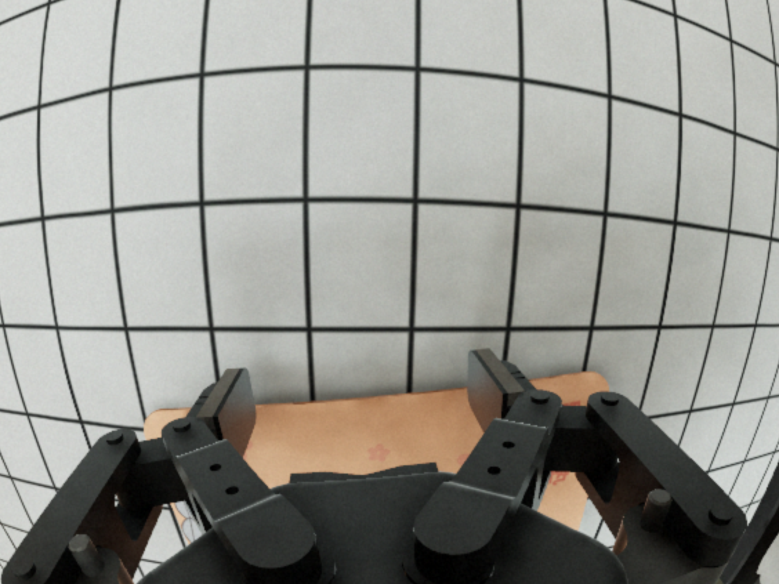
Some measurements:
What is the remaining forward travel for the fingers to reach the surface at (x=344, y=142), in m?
0.013 m from the fingertips.
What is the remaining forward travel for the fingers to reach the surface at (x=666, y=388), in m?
0.012 m from the fingertips.
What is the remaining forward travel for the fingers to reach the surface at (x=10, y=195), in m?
0.015 m from the fingertips.
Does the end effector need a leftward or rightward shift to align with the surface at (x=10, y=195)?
Going by the photo, left.
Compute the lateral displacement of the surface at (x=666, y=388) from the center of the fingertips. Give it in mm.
Maybe 149 mm to the right.
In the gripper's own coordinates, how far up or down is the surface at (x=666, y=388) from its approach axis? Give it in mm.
Go 20 mm down.
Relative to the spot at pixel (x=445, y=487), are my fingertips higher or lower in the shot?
The fingertips are higher in the shot.
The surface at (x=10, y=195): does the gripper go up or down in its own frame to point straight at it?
It's up.
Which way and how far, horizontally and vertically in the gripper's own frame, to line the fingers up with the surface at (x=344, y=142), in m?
You'd move 0.004 m to the left and 0.083 m up.
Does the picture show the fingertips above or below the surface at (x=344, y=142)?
The fingertips appear below the surface at (x=344, y=142) in the picture.
